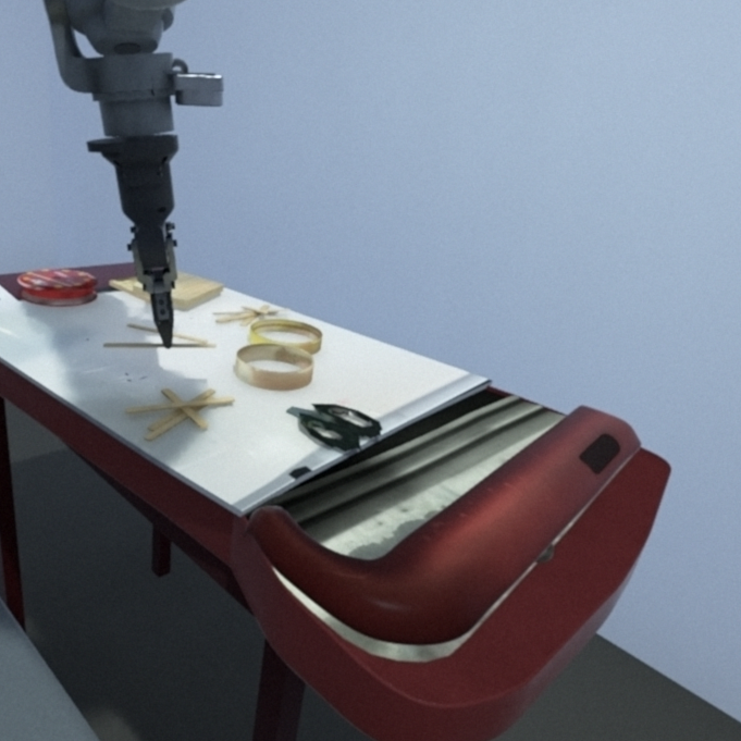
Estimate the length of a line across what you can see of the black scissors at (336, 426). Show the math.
Actual span ~ 9.5 cm
Edge pixels: (286, 412), (373, 437)
Apparent span = sqrt((373 - 286)**2 + (437 - 412)**2) = 91 px
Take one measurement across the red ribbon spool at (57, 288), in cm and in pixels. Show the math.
Actual span ~ 9.3 cm
Edge pixels: (23, 288), (93, 288)
Apparent span = 93 - 23 = 70 px
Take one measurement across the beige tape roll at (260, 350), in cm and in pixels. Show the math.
Actual span ~ 8.9 cm
Edge pixels: (235, 366), (314, 366)
Apparent span = 314 - 235 = 79 px
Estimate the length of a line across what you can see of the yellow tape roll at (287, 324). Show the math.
Actual span ~ 9.8 cm
Edge pixels: (250, 328), (321, 340)
Apparent span = sqrt((321 - 250)**2 + (340 - 328)**2) = 72 px
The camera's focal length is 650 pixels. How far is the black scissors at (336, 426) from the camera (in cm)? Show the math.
Depth = focal length * actual span / apparent span = 650 * 9.5 / 91 = 67.9 cm
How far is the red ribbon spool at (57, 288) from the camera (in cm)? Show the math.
Depth = focal length * actual span / apparent span = 650 * 9.3 / 70 = 86.4 cm
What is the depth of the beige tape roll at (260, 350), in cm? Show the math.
Depth = focal length * actual span / apparent span = 650 * 8.9 / 79 = 73.2 cm
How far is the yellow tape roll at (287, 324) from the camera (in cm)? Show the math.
Depth = focal length * actual span / apparent span = 650 * 9.8 / 72 = 88.5 cm
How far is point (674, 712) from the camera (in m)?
1.27
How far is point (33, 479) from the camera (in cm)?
175.0
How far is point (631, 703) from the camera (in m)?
1.28
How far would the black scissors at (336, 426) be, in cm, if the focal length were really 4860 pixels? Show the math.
Depth = focal length * actual span / apparent span = 4860 * 9.5 / 91 = 507.4 cm
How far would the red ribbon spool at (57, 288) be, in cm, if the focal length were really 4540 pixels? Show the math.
Depth = focal length * actual span / apparent span = 4540 * 9.3 / 70 = 603.2 cm
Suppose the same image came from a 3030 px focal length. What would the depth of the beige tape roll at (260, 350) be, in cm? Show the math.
Depth = focal length * actual span / apparent span = 3030 * 8.9 / 79 = 341.4 cm
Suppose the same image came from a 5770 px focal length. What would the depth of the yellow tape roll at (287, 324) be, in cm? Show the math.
Depth = focal length * actual span / apparent span = 5770 * 9.8 / 72 = 785.4 cm
